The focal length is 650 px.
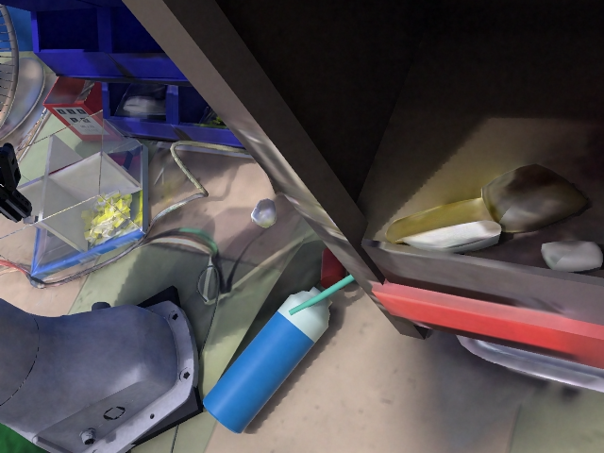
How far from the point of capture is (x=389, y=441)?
1.995ft

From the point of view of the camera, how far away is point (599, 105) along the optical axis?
0.472 metres

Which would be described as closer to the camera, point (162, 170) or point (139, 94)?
point (139, 94)

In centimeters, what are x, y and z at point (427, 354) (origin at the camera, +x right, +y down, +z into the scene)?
(12.3, 12.5, 63.4)

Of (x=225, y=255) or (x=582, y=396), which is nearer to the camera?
(x=582, y=396)

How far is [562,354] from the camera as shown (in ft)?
1.663

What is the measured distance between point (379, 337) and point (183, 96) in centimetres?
39.3

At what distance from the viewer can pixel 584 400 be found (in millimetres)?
555

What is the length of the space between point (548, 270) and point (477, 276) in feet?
0.180

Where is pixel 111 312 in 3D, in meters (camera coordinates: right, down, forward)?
(-0.213, 0.097, 0.729)

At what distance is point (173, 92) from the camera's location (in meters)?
0.810

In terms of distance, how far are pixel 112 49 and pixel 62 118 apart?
0.342 meters

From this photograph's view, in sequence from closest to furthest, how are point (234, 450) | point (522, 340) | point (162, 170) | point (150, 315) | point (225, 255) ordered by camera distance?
point (522, 340), point (234, 450), point (150, 315), point (225, 255), point (162, 170)

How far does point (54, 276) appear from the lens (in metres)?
0.927

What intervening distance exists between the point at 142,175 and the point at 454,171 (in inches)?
21.98

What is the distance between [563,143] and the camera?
46.9 centimetres

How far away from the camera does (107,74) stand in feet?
2.528
